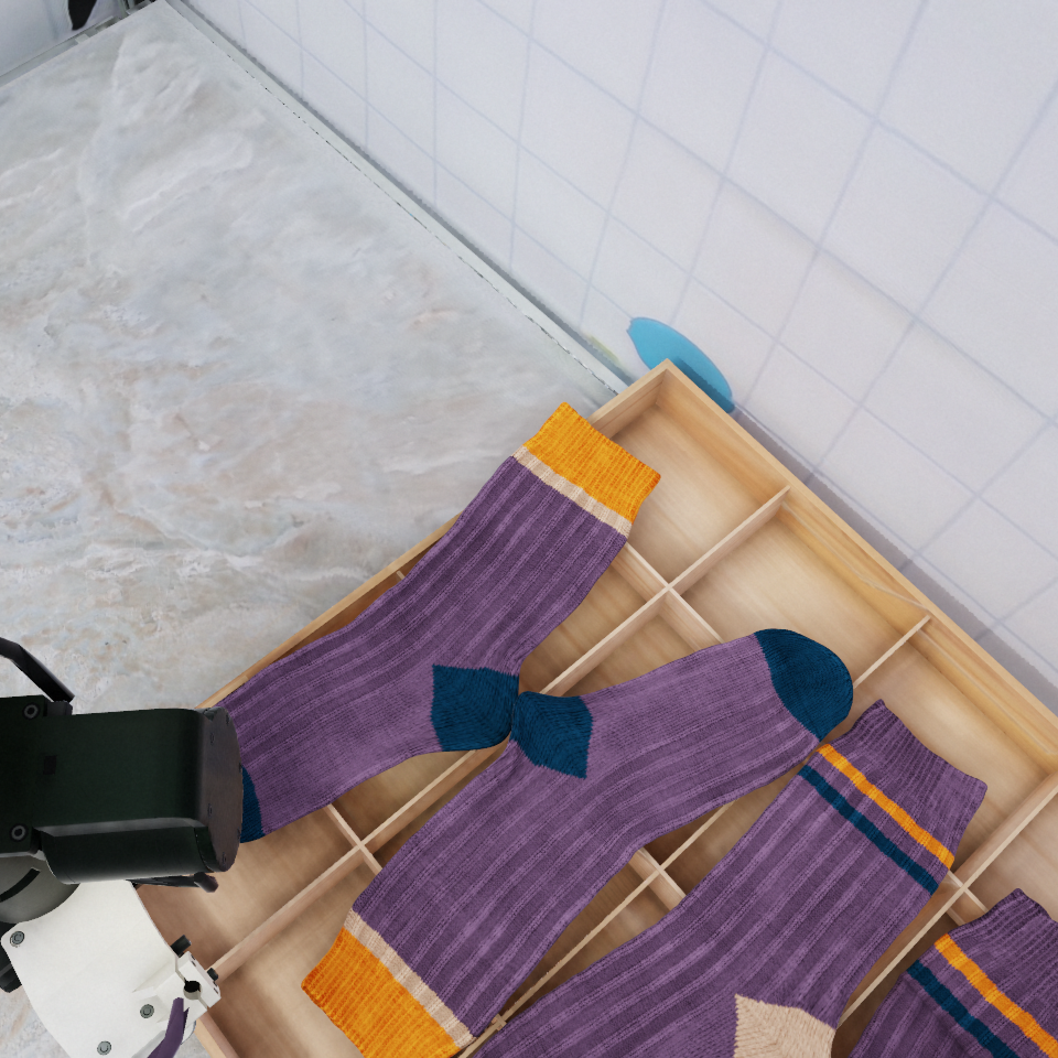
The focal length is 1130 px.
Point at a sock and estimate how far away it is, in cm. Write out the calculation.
Position in the image: (702, 716)
Edge pixels: (325, 1013), (777, 629)
Size in the image = √((777 - 325)² + (1013 - 629)²) = 593 px
Actual size ≈ 30.5 cm
Depth = focal length × actual size / size in the image = 1130 × 30.5 / 593 = 58.1 cm
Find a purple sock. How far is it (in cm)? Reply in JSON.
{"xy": [433, 623], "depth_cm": 62.5}
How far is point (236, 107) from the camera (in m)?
0.852
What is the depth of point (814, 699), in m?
0.614
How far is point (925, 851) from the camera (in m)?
0.583
